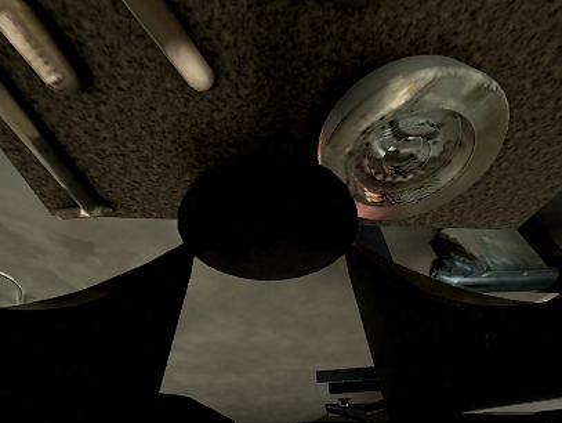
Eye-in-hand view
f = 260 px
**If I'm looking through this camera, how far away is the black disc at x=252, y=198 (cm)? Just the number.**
11.4

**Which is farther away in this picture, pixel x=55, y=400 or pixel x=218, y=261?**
pixel x=218, y=261

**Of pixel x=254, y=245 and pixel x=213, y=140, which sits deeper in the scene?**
pixel x=213, y=140

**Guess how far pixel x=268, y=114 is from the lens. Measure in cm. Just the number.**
15.5

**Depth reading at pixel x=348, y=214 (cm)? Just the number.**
12.5

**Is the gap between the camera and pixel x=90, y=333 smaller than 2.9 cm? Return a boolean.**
false

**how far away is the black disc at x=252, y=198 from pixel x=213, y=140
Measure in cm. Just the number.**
7.2

